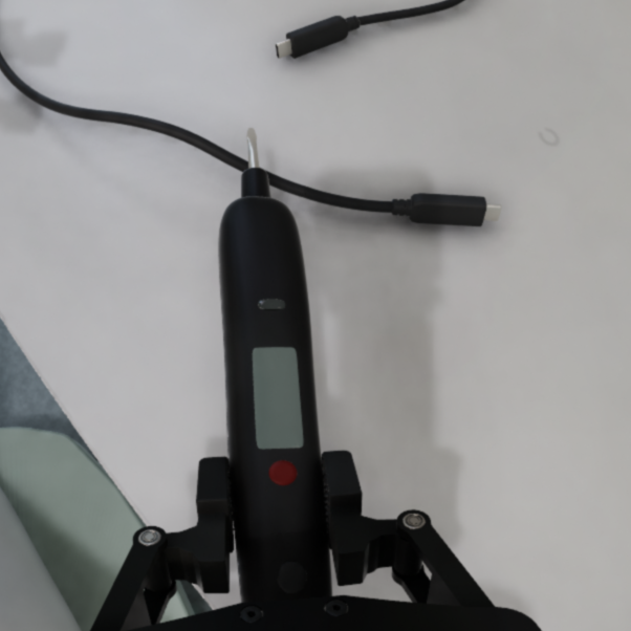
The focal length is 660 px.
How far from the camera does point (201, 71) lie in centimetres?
28.4

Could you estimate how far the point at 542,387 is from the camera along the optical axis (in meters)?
0.24

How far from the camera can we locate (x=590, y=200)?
0.27m

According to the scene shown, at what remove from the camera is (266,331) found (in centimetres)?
17.4

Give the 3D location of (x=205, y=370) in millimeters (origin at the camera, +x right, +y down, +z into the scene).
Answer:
(-39, 20, 233)

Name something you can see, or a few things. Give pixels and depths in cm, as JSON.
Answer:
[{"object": "black data cable", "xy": [314, 41], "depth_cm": 28.5}]

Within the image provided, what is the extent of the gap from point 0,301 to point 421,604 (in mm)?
196

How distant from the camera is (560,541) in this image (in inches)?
8.58

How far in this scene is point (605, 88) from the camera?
299mm

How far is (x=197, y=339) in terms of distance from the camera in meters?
0.24

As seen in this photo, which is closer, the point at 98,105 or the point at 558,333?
the point at 558,333

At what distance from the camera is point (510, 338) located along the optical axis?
0.24 metres

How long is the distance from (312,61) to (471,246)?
114mm

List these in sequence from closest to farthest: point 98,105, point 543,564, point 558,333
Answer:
point 543,564
point 558,333
point 98,105

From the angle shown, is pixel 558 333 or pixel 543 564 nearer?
pixel 543 564

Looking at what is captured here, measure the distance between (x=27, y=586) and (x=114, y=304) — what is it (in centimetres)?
61.7

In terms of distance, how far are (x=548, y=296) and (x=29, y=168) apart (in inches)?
8.74

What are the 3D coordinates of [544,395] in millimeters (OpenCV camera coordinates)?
(86, 30, 238)
